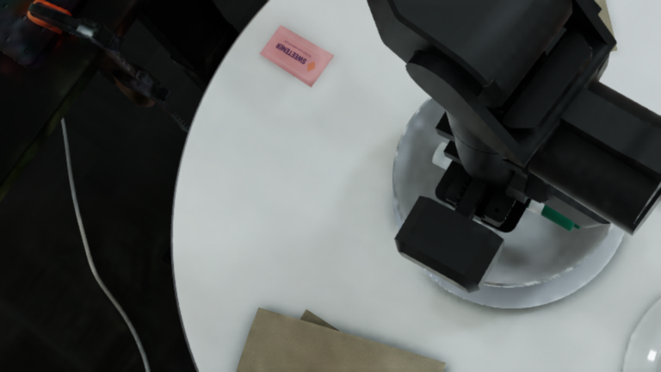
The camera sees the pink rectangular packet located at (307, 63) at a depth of 69.9 cm.
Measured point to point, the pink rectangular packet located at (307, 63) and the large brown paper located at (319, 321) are 23.5 cm apart.
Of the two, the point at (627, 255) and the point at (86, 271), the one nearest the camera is the point at (627, 255).
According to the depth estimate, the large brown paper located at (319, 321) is 63.4 cm from the camera.
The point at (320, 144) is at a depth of 67.8 cm.
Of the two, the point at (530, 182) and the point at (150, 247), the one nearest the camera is the point at (530, 182).
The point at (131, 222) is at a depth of 148.0 cm.
